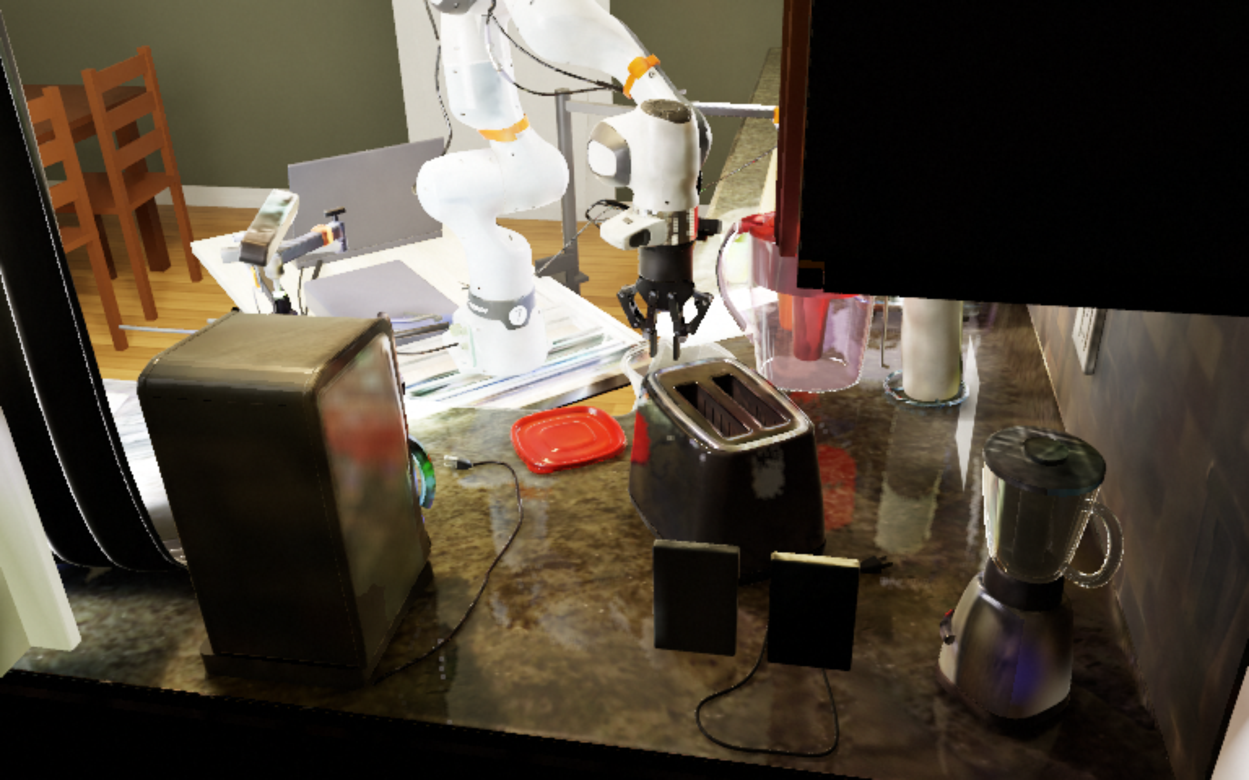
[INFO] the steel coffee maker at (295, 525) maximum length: 0.41 metres
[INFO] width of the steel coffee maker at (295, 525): 0.29 metres
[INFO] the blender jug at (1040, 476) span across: 0.11 metres
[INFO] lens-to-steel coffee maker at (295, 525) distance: 1.07 metres
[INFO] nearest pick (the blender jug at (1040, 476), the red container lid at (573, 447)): The blender jug
